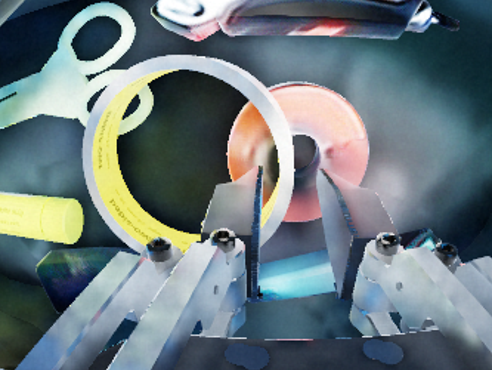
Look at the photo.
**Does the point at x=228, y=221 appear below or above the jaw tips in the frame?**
below

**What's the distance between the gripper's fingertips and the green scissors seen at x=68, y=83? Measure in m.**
0.120 m

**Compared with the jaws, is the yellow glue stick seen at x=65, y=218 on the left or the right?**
left

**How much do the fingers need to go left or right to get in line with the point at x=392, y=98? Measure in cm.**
5.7 cm right

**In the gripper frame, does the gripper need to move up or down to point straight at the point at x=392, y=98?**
up

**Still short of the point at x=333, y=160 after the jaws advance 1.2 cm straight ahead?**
yep

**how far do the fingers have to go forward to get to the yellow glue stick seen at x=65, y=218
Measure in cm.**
0.8 cm

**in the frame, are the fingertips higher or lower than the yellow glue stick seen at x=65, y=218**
higher

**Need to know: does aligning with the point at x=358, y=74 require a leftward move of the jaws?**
nope

